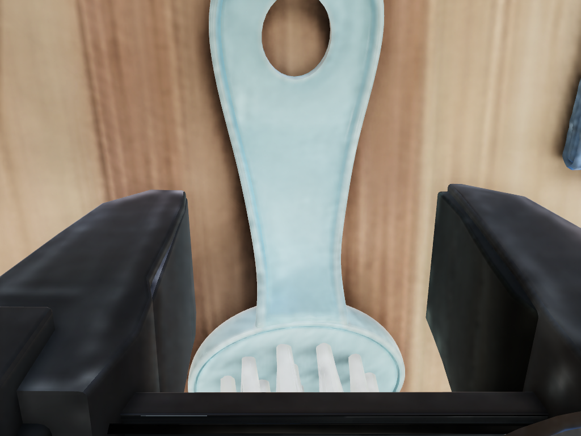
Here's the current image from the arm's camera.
(1) Distance from the end of the fingers to the light blue brush at [297, 234], please. I need it in centimetres.
Solution: 1.7 centimeters.
(2) In the end effector's frame, where vertically is the point at [428, 57] compared with the gripper's line of pointing in centimetres?
Solution: 2.6 centimeters up.
(3) Checking alignment with the point at [428, 57]: does the arm go left or right?
Solution: Right.
(4) How far forward is the point at [428, 57], measured from the fingertips along where the gripper points in centimetres?
Solution: 2.5 centimeters.
(5) If I'm the end effector, what's the offset to the point at [335, 191] from my fingertips in centimetres?
Solution: 0.5 centimeters right; 0.3 centimeters up; 2.0 centimeters forward.
(6) whats the distance gripper tips -> the point at [339, 282]
I need it in centimetres.
Solution: 1.6 centimeters.
